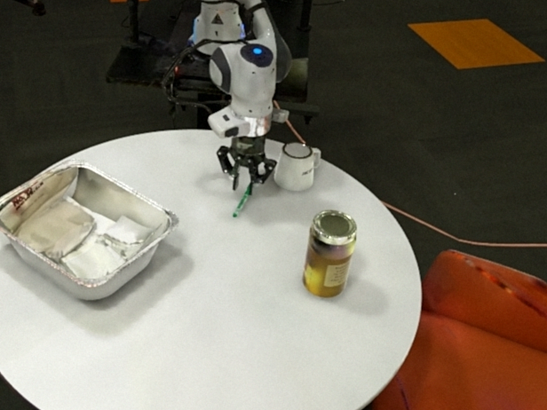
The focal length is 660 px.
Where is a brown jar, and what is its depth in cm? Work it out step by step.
Position in the image: (335, 268)
Edges: (304, 260), (348, 268)
Size in the image = √((348 - 304)² + (268 - 260)²) = 45 px
Real size ≈ 8.5 cm
Depth = focal length × real size / size in the image = 660 × 8.5 / 45 = 124.7 cm
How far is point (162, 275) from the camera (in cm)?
130.3
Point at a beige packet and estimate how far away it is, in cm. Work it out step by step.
Position in the image: (39, 223)
Edges: (31, 185), (78, 245)
Size in the image = √((78 - 31)² + (245 - 185)²) = 76 px
Real size ≈ 16.1 cm
Depth = focal length × real size / size in the image = 660 × 16.1 / 76 = 139.8 cm
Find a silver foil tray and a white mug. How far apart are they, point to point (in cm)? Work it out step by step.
Silver foil tray: pixel (138, 207), depth ≈ 135.6 cm
White mug: pixel (289, 178), depth ≈ 154.2 cm
Difference across the image ≈ 33.2 cm
Depth difference = 154.2 - 135.6 = 18.6 cm
Distance = √(difference across the image² + depth difference²) = √(33.2² + 18.6²) = 38.1 cm
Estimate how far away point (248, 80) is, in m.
1.29
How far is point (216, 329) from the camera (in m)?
1.20
